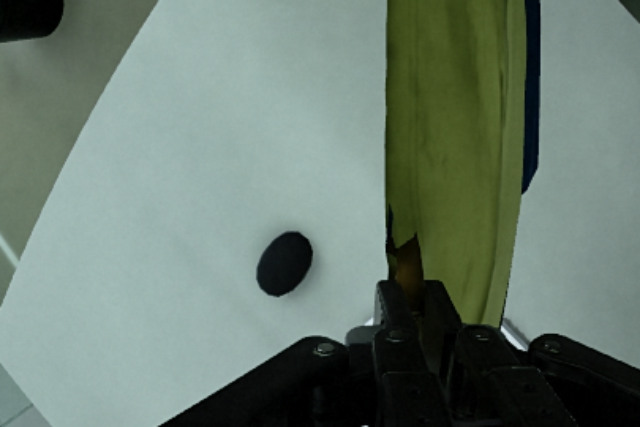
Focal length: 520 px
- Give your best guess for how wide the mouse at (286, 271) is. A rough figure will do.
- 6 cm
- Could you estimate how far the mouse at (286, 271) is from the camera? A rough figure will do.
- 60 cm
